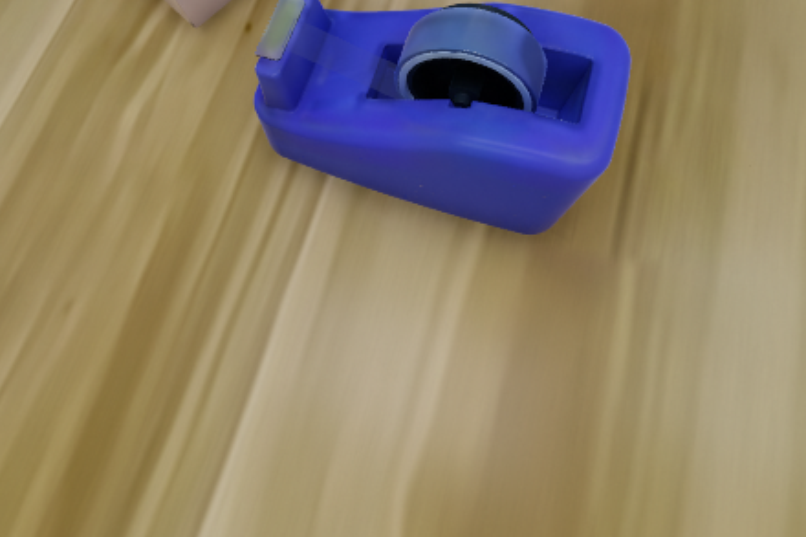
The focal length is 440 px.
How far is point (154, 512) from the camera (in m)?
0.14
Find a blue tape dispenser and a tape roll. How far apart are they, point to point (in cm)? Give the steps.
Blue tape dispenser: at (521, 167), depth ≈ 11.8 cm
Tape roll: at (482, 43), depth ≈ 10.6 cm
Difference across the image ≈ 3.2 cm
Depth difference = 11.8 - 10.6 = 1.2 cm
Distance = √(difference across the image² + depth difference²) = √(3.2² + 1.2²) = 3.4 cm
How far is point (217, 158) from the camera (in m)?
0.17
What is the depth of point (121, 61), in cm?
18.8
